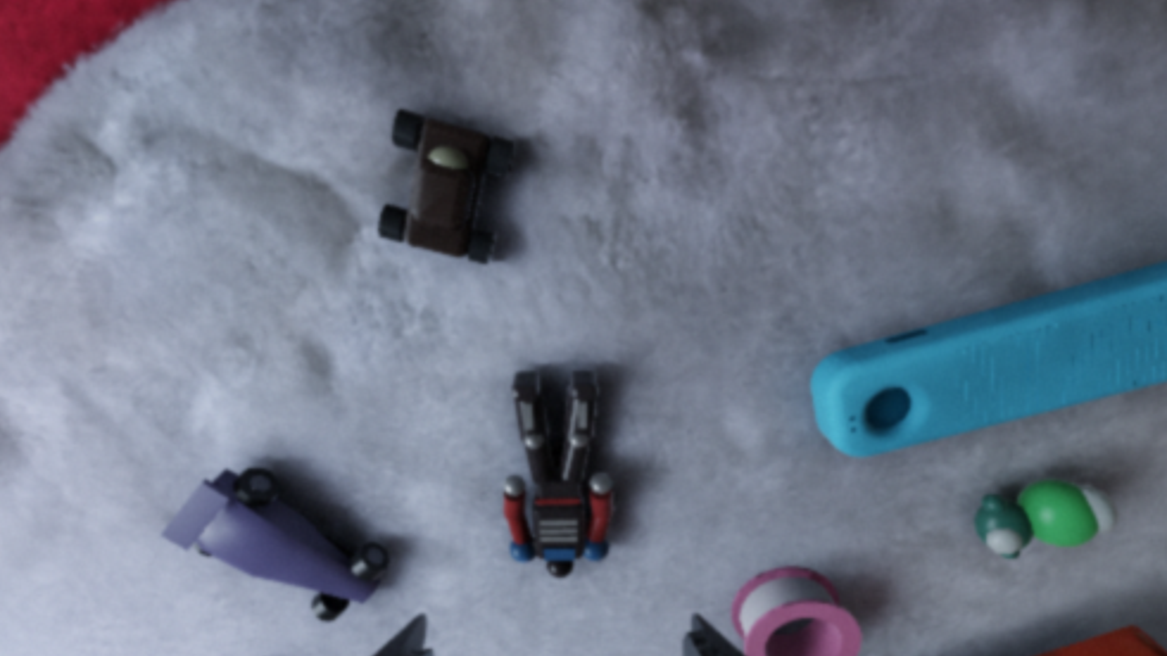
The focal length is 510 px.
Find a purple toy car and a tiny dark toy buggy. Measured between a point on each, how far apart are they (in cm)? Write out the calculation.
Purple toy car: at (272, 547), depth: about 17.5 cm
Tiny dark toy buggy: at (448, 219), depth: about 14.1 cm
Gap in the image plane: about 12.3 cm
Depth gap = 17.5 - 14.1 = 3.4 cm
Straight-line distance = sqrt(gap in the image plane^2 + depth gap^2) = sqrt(12.3^2 + 3.4^2) = 12.8 cm
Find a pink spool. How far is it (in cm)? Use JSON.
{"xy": [792, 590], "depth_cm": 19.1}
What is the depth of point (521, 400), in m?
0.16
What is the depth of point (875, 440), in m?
0.16
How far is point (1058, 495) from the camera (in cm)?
17.1
